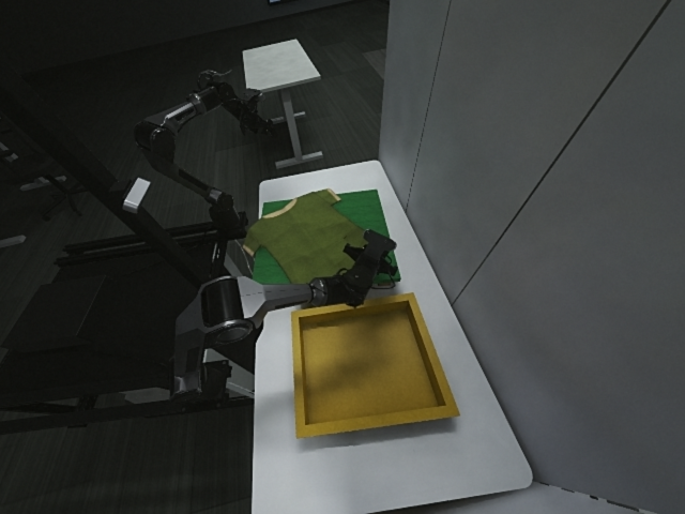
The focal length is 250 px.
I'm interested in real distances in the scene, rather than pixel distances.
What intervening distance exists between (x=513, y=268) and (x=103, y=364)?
1147 mm

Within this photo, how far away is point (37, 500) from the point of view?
1049 mm

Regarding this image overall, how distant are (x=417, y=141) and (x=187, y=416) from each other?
167.2cm

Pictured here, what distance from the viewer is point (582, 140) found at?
346 mm

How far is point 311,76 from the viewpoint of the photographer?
6.455 ft

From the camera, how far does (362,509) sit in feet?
1.717

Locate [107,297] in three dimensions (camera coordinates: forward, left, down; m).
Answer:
(0.824, 0.867, 0.146)

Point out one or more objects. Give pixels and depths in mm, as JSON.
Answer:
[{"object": "open container", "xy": [391, 352], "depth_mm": 702}]

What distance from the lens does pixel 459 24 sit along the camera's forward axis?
51.9 centimetres

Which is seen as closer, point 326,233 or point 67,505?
point 326,233

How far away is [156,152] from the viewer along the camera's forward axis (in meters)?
0.599

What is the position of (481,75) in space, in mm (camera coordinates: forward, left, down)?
(490, -251, -338)

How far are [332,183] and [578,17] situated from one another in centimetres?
90.1

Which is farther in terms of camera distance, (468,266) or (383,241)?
(468,266)

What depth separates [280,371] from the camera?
682 millimetres

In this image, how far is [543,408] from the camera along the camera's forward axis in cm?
51.1

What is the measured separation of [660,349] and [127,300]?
1272 mm

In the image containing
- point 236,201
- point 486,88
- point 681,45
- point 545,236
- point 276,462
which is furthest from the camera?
point 236,201
